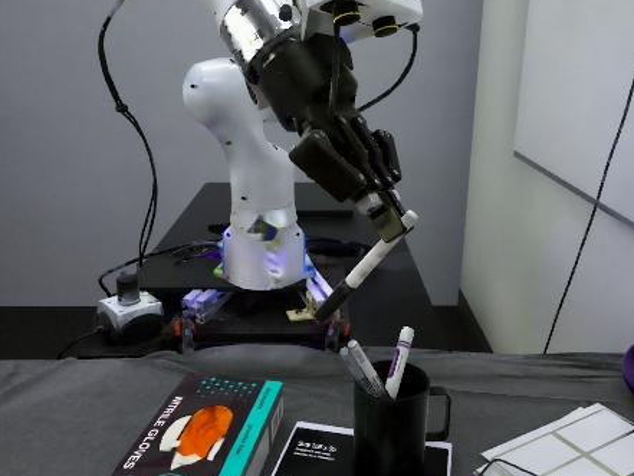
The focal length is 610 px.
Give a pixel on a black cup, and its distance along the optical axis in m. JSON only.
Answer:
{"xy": [381, 443], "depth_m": 0.654}

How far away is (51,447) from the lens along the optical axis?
0.759 meters

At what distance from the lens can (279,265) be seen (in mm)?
1067

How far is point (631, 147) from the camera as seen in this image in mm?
1215

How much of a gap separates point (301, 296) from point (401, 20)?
2.256ft

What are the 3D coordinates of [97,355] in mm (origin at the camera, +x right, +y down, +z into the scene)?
(-345, 185, 976)

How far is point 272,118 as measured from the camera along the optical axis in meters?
1.013

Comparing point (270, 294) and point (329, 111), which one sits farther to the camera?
point (270, 294)

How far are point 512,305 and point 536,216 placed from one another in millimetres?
368

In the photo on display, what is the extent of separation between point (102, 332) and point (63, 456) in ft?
0.961

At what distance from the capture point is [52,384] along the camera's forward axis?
89.5 cm

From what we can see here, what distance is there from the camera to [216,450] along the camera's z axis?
25.65 inches

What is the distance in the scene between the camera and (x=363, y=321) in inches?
42.64

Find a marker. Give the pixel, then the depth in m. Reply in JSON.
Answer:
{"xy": [354, 348], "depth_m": 0.597}

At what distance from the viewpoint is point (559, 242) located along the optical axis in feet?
5.254

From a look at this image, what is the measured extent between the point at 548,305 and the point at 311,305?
0.910 meters

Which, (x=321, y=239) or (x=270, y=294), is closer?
(x=270, y=294)

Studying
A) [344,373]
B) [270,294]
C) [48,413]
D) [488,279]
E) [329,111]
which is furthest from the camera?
[488,279]

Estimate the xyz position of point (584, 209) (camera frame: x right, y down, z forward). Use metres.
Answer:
(0.641, -0.069, 1.449)
